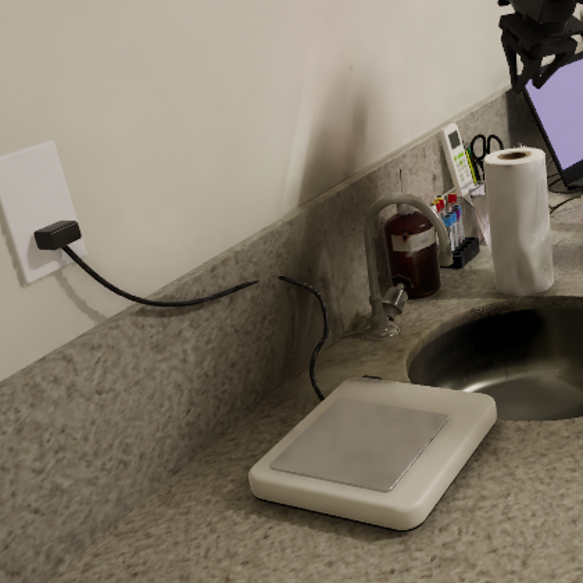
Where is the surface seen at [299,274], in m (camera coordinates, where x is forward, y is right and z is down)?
(1.147, 0.014, -0.023)

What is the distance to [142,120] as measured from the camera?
92.8 cm

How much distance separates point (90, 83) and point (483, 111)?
3.075 ft

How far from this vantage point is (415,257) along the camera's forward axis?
50.35 inches

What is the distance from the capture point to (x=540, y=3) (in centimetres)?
102.1

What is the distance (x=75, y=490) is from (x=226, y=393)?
233mm

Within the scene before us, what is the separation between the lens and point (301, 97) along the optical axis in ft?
3.793

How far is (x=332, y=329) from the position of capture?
1223 mm

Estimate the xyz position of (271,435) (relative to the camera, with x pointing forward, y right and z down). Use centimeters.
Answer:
(101.7, -2.0, 16.9)

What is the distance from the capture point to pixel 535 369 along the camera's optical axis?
4.186 ft

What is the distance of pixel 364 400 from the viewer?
98.8 cm

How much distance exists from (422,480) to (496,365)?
0.504 m

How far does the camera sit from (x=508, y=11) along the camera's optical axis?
1721 mm
